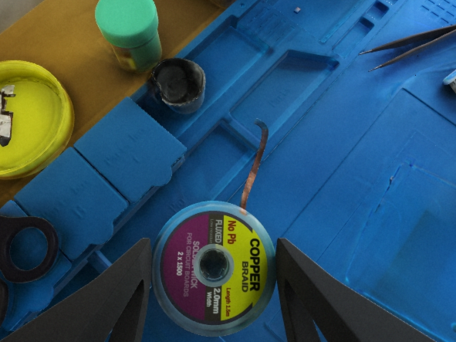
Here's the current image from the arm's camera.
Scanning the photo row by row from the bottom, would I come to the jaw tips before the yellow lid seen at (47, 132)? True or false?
True.

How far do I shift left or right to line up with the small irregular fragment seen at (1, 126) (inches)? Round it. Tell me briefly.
I'd say 5 inches to the left.

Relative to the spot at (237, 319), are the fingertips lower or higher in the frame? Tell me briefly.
The fingertips are higher in the frame.

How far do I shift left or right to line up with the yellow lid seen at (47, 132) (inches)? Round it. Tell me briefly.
I'd say 4 inches to the left.

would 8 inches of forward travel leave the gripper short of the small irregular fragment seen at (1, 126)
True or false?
False

